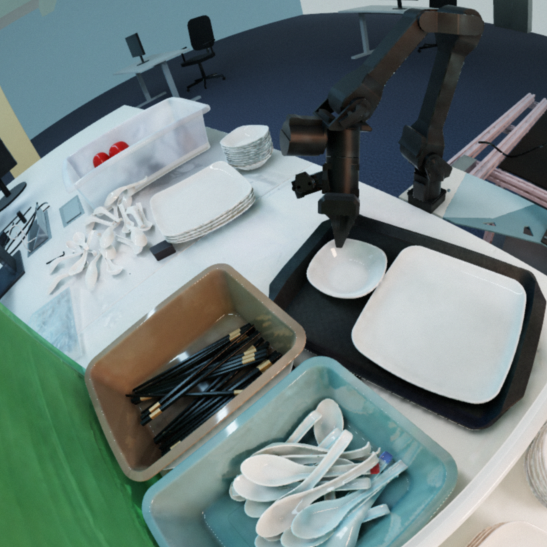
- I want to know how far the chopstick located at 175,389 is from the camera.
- approx. 48 centimetres
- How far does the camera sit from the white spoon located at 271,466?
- approx. 36 centimetres
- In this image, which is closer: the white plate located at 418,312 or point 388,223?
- the white plate located at 418,312
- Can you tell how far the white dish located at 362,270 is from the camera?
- approx. 57 centimetres
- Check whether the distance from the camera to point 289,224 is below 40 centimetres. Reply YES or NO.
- NO
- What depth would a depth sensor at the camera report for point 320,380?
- approx. 40 centimetres
